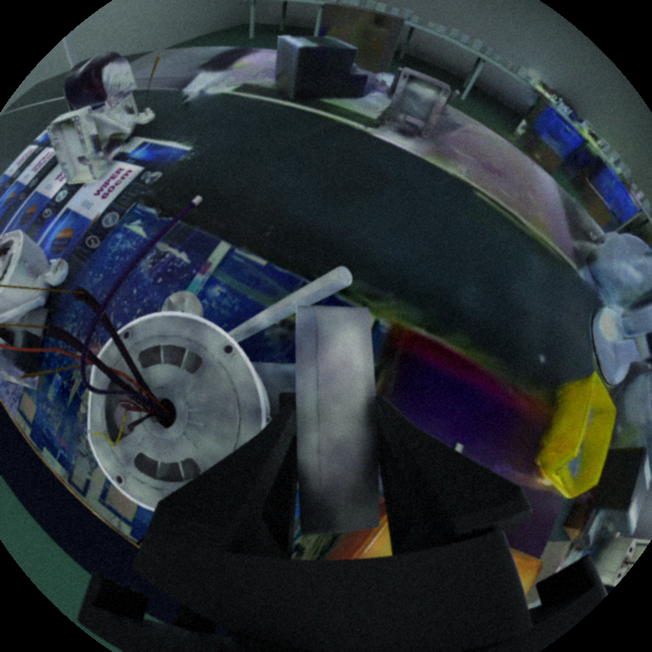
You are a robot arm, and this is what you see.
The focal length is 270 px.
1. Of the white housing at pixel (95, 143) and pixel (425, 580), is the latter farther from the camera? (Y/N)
N
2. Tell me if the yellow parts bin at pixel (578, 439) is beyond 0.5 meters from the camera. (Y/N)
N
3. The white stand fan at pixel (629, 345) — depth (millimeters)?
about 294 millimeters
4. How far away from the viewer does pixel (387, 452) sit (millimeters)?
about 95 millimeters
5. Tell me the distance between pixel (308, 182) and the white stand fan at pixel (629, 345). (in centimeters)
about 70.2 centimeters
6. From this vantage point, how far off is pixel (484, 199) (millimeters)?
about 431 millimeters
